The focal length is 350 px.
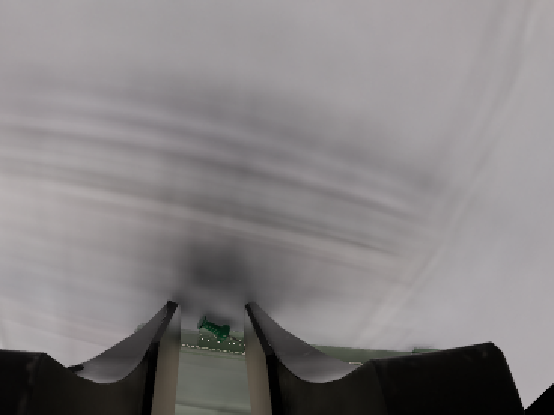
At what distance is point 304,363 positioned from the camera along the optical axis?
0.075 metres

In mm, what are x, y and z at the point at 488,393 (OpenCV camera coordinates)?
(25, 19, 31)

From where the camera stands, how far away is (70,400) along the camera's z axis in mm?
32

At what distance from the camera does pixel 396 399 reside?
0.097 feet

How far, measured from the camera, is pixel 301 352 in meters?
0.083

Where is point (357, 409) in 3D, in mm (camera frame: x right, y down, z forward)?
(11, 23, 36)

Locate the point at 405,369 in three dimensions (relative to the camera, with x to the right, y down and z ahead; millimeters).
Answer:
(14, 16, 32)

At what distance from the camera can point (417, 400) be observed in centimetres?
3.0

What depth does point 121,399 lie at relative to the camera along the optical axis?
5.3 centimetres

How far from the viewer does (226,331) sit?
0.462 feet

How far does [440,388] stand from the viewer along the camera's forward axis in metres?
0.031

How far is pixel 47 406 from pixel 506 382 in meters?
0.053

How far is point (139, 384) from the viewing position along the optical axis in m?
0.068
